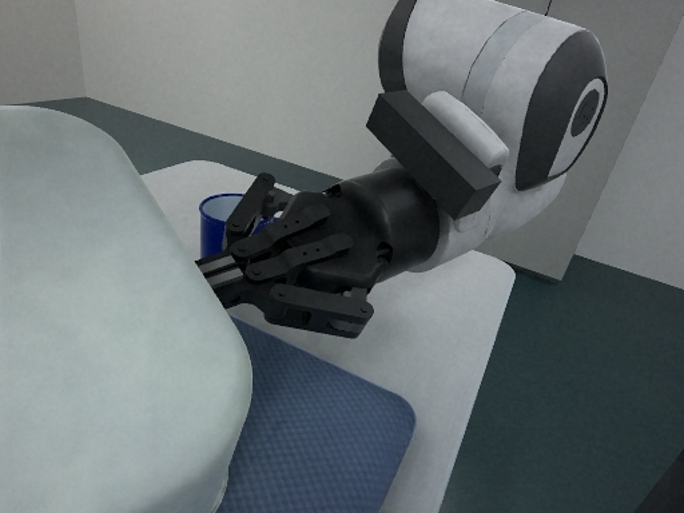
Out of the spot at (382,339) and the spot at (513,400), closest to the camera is the spot at (382,339).
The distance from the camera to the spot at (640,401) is 5.2 ft.
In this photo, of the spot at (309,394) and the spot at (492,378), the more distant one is the spot at (492,378).
